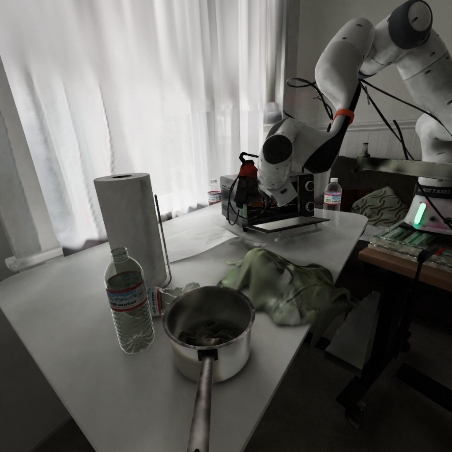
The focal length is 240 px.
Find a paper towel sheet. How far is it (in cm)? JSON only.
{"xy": [186, 244], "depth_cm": 84.9}
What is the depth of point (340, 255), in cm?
74.6
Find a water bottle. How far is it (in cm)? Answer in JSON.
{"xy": [137, 335], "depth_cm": 41.3}
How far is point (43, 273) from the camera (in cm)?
71.8
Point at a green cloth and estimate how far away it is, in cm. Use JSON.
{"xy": [276, 288], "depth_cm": 54.8}
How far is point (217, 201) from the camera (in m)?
1.060
